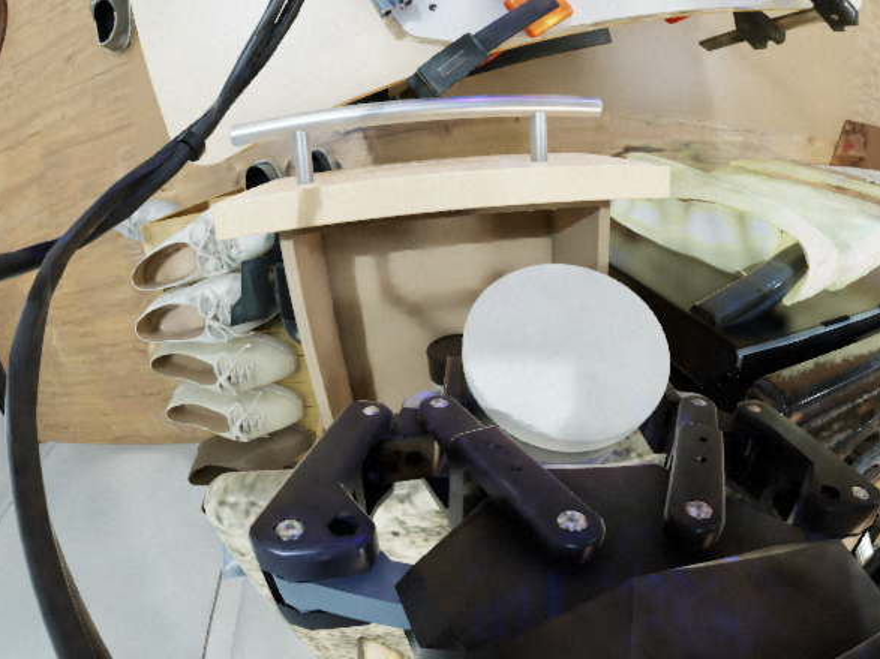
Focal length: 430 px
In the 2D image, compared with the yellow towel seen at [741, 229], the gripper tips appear lower.
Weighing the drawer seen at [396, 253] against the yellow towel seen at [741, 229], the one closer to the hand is the drawer.
